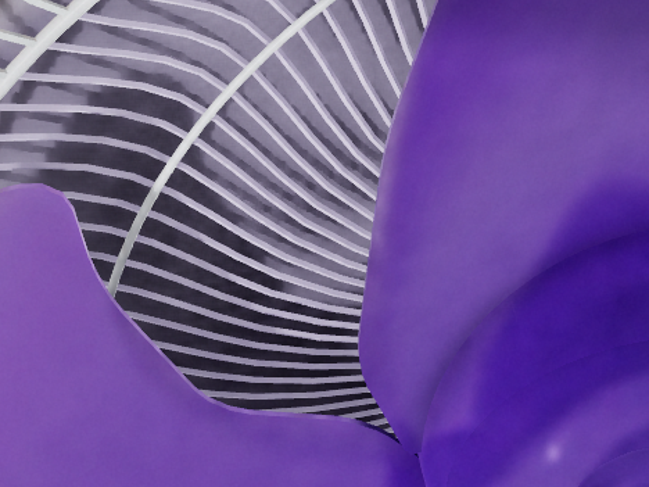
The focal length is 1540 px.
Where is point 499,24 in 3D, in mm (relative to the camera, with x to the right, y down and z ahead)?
(30, -38, 265)

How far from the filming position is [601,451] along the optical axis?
320 millimetres

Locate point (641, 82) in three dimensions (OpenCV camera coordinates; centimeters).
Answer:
(6.0, -3.0, 29.0)

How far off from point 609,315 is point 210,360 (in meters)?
0.106

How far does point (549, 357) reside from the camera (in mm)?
311

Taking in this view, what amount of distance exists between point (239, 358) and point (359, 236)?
0.131 ft

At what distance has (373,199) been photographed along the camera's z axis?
33.7 centimetres

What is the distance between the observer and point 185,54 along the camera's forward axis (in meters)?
0.322

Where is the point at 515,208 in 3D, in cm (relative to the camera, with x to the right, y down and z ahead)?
(3.8, -0.7, 30.3)

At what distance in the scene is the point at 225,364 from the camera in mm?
374

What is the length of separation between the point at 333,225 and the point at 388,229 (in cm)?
6.6

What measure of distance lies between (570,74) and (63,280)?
10.4cm

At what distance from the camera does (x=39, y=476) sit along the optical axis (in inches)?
12.92

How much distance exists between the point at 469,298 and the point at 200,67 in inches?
2.94

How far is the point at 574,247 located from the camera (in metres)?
0.322

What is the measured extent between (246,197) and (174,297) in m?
0.032

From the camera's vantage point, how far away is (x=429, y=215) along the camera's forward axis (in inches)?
11.50

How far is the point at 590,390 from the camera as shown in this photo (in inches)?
12.16
